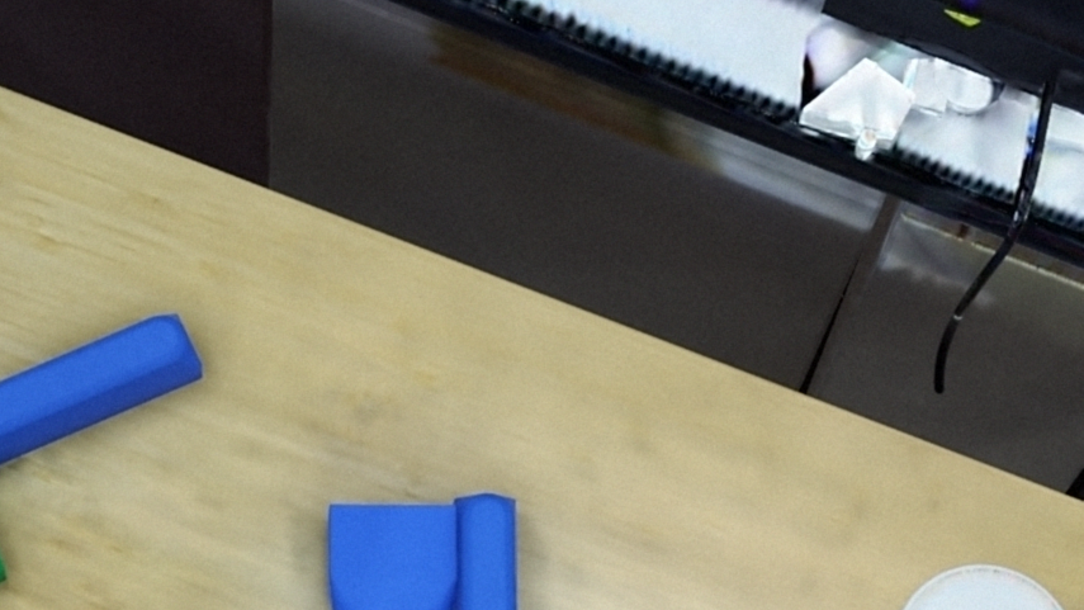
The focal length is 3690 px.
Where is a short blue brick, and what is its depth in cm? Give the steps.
Pixel: (380, 547)
Edges: (328, 567), (457, 567)
Size in the image = 457 − 328 = 129 px
Actual size ≈ 6.4 cm
Depth = focal length × actual size / size in the image = 3690 × 6.4 / 129 = 183.1 cm
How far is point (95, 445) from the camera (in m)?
1.885
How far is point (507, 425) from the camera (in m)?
1.899
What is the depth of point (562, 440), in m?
1.899
